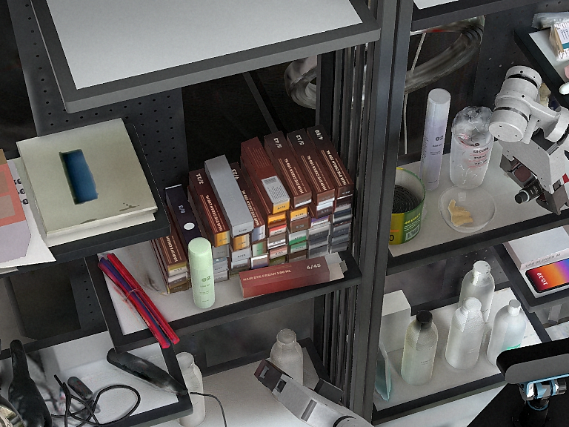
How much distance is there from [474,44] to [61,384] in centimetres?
122.2

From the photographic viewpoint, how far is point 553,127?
210.8 centimetres

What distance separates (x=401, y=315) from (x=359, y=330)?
40.0 cm

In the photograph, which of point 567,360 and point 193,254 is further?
point 193,254

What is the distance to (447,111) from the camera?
2.471 m

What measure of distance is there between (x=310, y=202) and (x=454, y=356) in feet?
2.825

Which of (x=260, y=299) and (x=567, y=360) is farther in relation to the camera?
(x=260, y=299)

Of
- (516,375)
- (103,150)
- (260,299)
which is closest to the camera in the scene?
(516,375)

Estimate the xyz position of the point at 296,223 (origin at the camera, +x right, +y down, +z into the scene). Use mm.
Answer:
(25, 21, 2410)

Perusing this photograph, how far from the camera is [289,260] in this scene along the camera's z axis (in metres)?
2.493

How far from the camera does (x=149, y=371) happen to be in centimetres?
266.6

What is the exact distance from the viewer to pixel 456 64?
277.8 centimetres

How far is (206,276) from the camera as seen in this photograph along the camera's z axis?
2.345 m

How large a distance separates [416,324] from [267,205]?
2.237 ft

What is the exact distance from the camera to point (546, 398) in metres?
2.030

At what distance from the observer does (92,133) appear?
2294mm

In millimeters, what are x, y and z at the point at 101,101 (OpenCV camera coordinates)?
(-297, -180, 1877)
